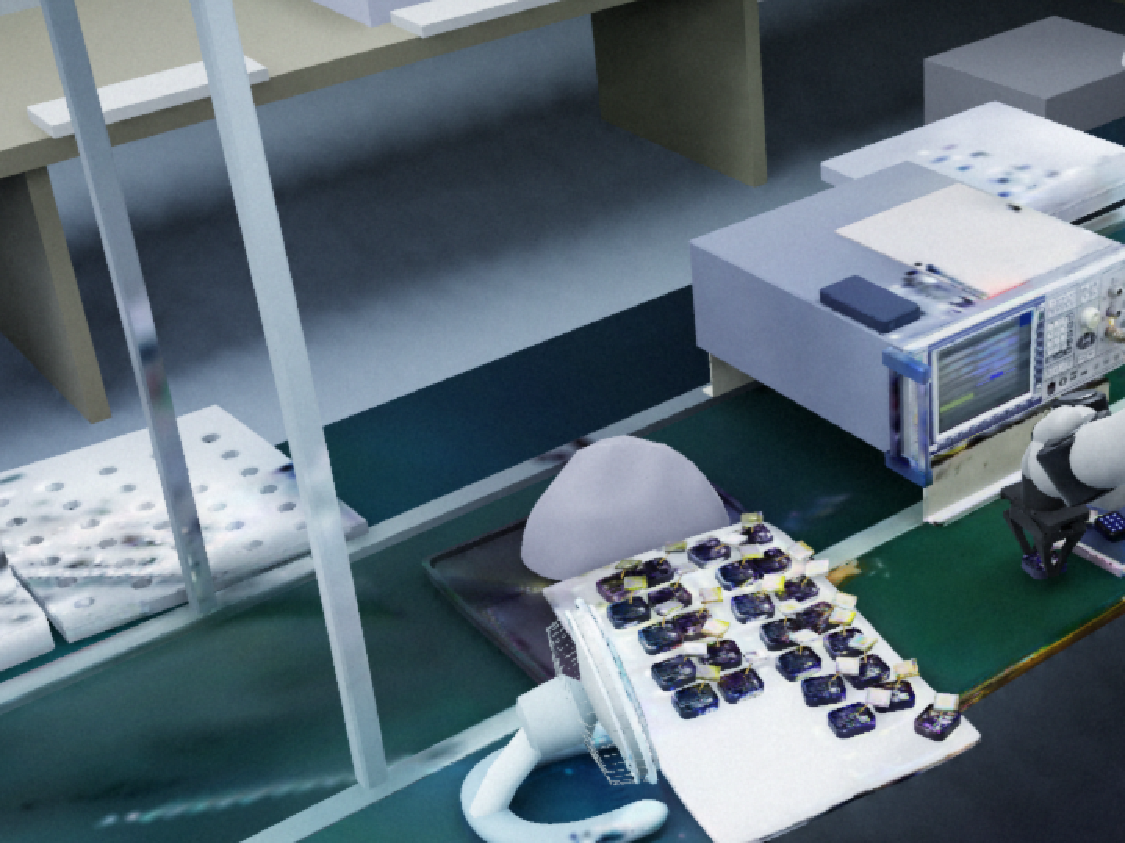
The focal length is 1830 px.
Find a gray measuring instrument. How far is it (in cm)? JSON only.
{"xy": [927, 363], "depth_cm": 227.8}
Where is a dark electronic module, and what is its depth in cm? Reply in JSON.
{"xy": [812, 688], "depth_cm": 209.9}
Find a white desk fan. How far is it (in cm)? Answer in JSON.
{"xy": [600, 717], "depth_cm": 191.0}
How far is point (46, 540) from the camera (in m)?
2.470
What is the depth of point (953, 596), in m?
2.273
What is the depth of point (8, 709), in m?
2.205
